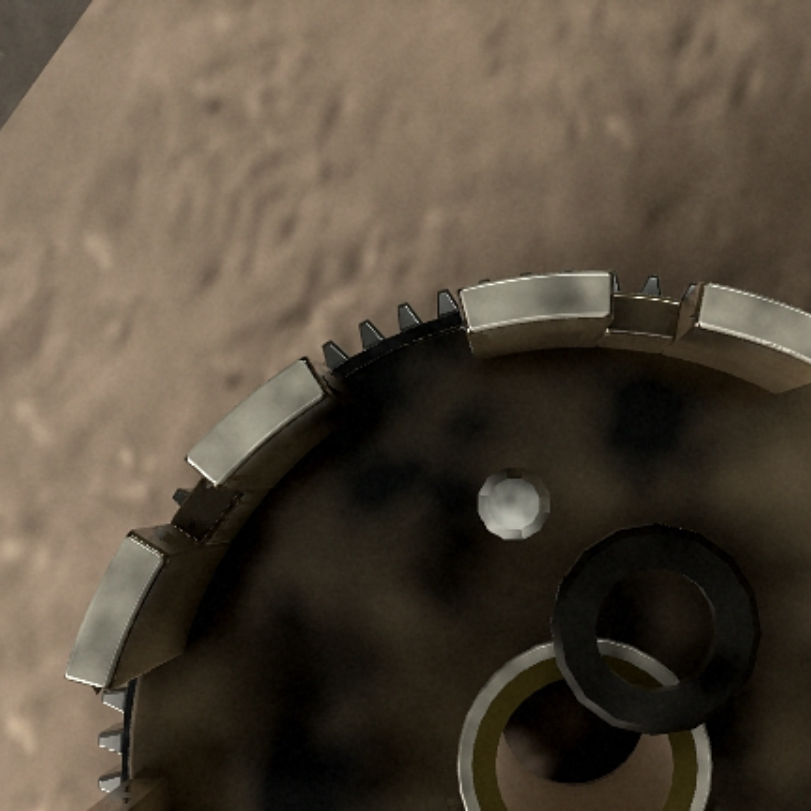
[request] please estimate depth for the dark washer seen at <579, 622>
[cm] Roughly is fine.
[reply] 15 cm
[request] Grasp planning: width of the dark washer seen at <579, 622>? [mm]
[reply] 24 mm
